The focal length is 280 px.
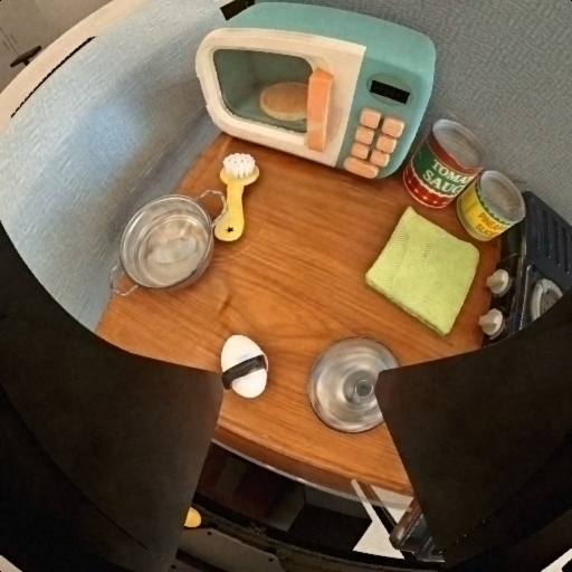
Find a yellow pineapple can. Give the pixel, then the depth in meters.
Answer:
(492, 188), 0.242 meters

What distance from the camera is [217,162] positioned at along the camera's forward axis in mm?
296

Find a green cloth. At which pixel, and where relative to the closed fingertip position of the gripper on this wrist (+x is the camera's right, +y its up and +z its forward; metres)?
[421, 249], offset (0.135, 0.075, 0.161)

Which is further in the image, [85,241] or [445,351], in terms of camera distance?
[85,241]

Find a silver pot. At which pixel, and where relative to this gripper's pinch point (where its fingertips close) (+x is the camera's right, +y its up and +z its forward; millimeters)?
(165, 227), offset (-134, 101, 172)

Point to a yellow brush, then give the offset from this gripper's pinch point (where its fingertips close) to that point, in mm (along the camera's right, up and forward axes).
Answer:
(239, 170), offset (-52, 154, 159)

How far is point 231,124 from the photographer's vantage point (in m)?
0.28

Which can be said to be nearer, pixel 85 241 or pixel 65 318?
pixel 65 318

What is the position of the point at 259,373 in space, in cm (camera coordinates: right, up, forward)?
(-2.1, -7.0, 21.5)

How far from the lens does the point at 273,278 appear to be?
10.34 inches

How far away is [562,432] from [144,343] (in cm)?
28.9

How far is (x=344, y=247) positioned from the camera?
0.27 metres

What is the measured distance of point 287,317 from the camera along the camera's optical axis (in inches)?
10.00

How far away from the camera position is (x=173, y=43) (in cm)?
31.0

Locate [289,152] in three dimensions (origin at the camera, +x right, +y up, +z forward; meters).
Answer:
(0.004, 0.154, 0.295)

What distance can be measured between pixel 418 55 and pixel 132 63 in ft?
1.27

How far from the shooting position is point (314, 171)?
0.29m

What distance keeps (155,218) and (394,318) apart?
0.880 feet

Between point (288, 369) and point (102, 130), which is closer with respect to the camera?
point (288, 369)

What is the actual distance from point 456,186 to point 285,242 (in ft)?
0.62

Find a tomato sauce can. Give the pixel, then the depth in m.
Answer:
[440,172], 0.229 m

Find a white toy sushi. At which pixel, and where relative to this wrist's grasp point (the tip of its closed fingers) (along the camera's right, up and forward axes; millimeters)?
(241, 371), offset (-40, -28, 104)

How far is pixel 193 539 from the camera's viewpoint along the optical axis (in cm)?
19.0
